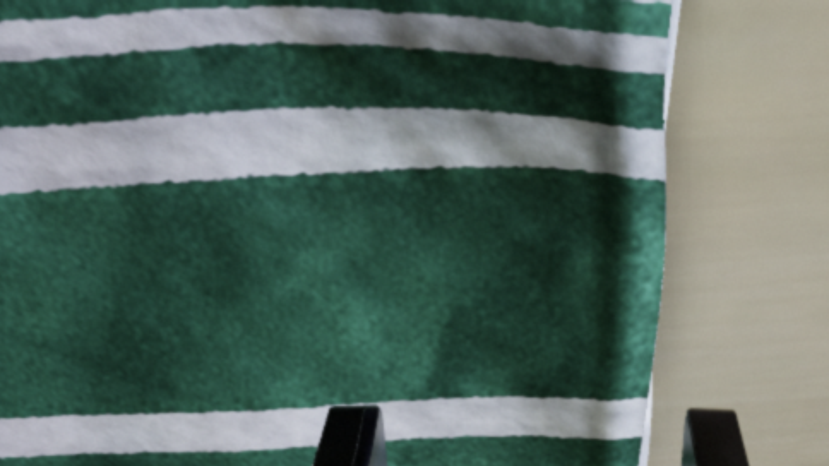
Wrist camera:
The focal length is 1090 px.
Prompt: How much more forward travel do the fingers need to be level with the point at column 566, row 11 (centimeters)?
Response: 2.7 cm.

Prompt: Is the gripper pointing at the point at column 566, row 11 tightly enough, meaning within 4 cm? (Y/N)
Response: N.

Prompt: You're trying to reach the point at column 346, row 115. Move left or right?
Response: Left.

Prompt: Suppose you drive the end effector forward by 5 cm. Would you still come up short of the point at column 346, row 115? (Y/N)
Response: N.

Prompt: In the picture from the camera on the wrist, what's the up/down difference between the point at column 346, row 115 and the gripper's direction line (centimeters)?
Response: 3.8 cm up.

